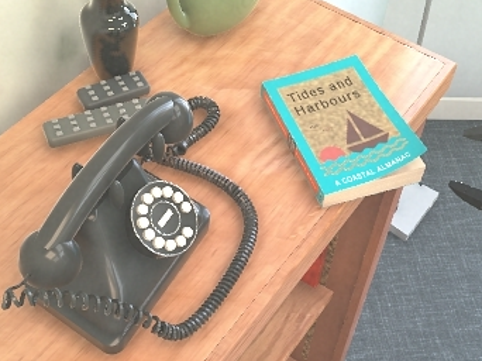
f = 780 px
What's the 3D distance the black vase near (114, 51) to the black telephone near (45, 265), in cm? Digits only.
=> 35.5
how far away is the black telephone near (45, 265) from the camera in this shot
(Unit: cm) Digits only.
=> 69.1
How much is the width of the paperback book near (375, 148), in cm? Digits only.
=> 14.1
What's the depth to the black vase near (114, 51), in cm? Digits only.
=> 95.2
